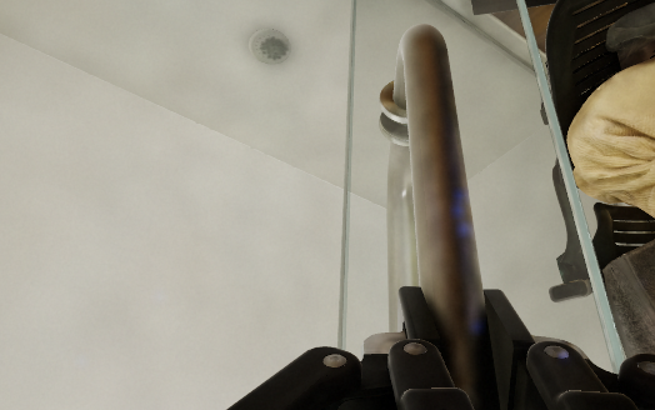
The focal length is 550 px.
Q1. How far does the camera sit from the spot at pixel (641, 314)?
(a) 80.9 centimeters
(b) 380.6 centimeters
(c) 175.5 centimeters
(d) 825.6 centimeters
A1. a

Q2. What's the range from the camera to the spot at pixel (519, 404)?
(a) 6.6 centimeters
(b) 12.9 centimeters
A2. b

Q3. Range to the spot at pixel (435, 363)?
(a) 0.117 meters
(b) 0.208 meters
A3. a

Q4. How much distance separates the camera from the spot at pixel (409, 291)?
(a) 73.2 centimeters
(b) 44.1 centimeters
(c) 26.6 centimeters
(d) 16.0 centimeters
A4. d

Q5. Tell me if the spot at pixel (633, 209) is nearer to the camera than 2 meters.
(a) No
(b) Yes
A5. b

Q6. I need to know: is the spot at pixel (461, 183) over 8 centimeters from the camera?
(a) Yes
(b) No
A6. a

